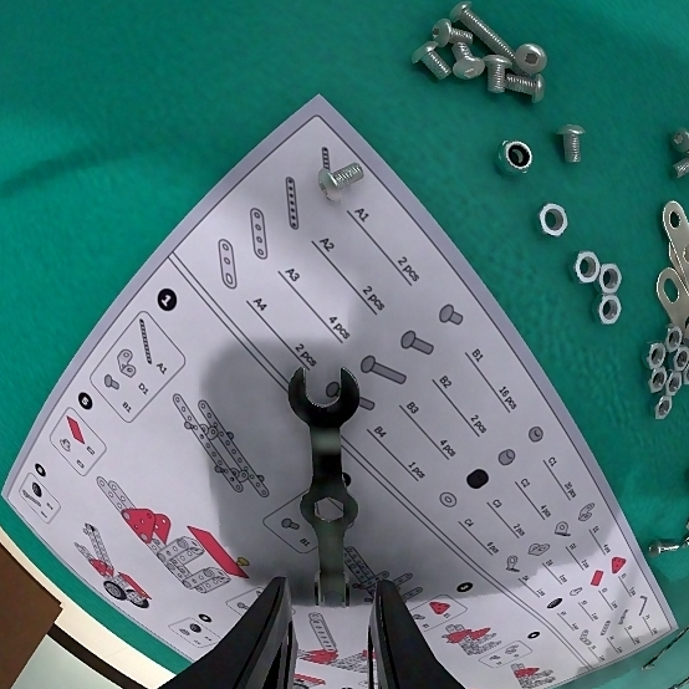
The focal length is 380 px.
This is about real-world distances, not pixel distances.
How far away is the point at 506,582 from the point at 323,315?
0.10m

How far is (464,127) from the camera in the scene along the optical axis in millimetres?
63

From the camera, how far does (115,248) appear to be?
0.234 feet

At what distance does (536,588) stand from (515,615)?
0.01 metres

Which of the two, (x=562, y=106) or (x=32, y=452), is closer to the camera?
(x=562, y=106)

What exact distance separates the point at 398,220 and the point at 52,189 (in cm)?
8.3

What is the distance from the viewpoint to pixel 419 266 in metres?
0.07

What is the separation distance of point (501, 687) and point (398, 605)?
0.12m

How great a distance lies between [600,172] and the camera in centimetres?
6.4

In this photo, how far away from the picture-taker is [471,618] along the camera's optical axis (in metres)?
0.10

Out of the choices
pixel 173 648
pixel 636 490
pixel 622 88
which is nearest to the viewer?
pixel 622 88

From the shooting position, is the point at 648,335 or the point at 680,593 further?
the point at 680,593

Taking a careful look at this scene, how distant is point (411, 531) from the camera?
8.6cm

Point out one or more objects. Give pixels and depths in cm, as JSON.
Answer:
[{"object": "screw", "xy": [342, 175], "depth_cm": 6.1}, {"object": "nut", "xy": [613, 297], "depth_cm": 6.7}, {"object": "small wrench", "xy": [325, 481], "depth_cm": 8.0}]

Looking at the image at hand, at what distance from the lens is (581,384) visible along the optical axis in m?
0.08

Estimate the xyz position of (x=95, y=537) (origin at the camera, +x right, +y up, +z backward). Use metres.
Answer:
(-0.081, -0.063, -0.093)

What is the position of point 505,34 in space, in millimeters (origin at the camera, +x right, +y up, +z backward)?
(35, 67, -56)

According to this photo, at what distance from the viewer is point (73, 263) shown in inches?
2.84
